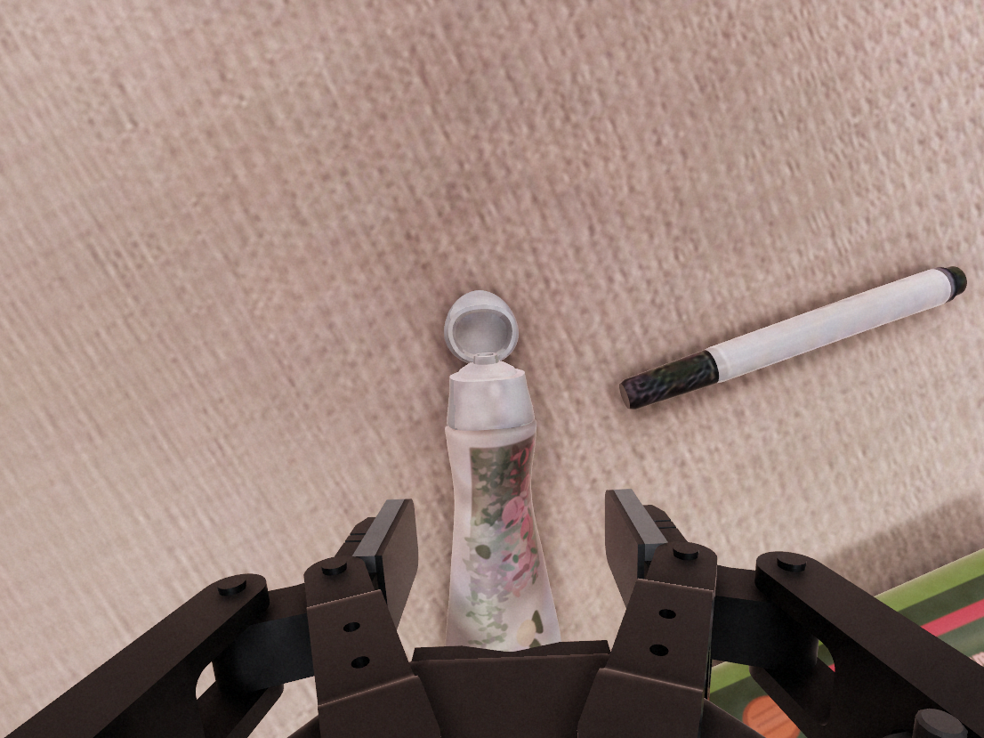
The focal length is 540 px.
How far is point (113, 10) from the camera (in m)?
0.205
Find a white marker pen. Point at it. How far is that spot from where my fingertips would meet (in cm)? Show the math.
Where the fingertips would meet: pixel (510, 530), depth ≈ 15.3 cm
White marker pen: pixel (858, 319), depth ≈ 21.8 cm
Ahead = object depth - fingertip depth = 21.8 - 15.3 = 6.5 cm
Right of the fingertips ≈ 14.0 cm
Down from the fingertips ≈ -7.2 cm
Distance = √(ahead² + right² + down²) = √(6.5² + 14.0² + (-7.2)²) = 17.0 cm
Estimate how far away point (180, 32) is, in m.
0.207
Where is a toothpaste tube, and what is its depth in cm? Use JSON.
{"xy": [495, 593], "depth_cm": 20.6}
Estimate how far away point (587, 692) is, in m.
0.075
